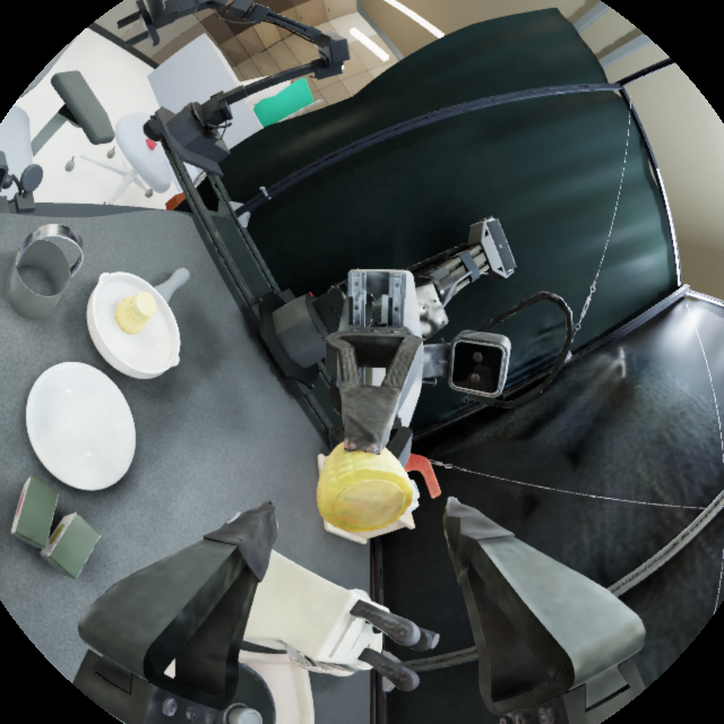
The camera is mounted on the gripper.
| estimated depth of the white frying pan @ x=161, y=353 | 26.2 cm |
| the grey metal container @ x=60, y=265 depth estimate | 15.0 cm |
| the white plate @ x=67, y=428 camera range | 14.0 cm |
| 3D dist the surface at x=648, y=283 to the white plate @ x=67, y=428 | 132.1 cm |
| range to the green block @ x=49, y=491 | 9.0 cm |
| closest to lens, the surface at x=597, y=416 or the yellow ribbed dome @ x=364, y=482 | the yellow ribbed dome @ x=364, y=482 |
